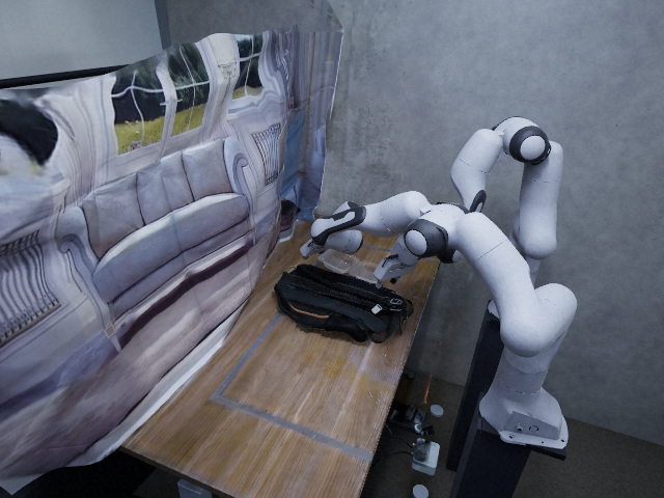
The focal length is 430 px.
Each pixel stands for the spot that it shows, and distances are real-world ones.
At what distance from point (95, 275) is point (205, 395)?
0.456m

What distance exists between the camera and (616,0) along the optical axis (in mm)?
1509

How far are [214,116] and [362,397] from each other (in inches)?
37.09

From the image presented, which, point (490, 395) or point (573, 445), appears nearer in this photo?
point (490, 395)

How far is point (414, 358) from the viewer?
248.3cm

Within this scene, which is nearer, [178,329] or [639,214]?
[178,329]

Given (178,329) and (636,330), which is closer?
(178,329)

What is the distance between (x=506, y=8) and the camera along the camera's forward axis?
1633 mm

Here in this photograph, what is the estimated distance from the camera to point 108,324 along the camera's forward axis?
1012 millimetres

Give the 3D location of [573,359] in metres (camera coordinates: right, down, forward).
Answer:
(1.192, 0.546, 2.133)

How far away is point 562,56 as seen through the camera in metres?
1.634

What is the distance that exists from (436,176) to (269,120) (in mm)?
863

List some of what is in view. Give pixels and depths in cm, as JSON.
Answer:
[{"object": "black backpack", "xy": [316, 308], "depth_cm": 148.7}]

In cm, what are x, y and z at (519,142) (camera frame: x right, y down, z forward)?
(52.2, -29.6, 120.3)

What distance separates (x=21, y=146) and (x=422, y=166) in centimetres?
159.5

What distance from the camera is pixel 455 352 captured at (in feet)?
7.752

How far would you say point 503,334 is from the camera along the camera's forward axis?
0.972 meters

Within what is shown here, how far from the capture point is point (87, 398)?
0.965 meters
